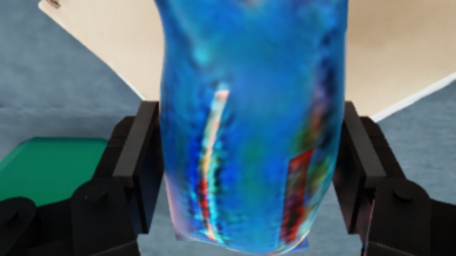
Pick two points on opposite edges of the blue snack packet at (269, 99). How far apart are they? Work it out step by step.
Physical size ~ 5.3 cm
Endpoints: (159, 97), (344, 102)
Apparent size = sqrt((344 - 159)**2 + (102 - 97)**2) = 185 px
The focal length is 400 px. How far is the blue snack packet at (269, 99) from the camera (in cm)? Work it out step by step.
Distance = focal length * physical size / apparent size = 400 * 5.3 / 185 = 11.5 cm
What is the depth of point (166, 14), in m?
0.101
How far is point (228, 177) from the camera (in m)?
0.116
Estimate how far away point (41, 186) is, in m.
0.188
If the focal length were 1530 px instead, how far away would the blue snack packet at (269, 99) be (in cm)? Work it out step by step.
Distance = focal length * physical size / apparent size = 1530 * 5.3 / 185 = 43.8 cm
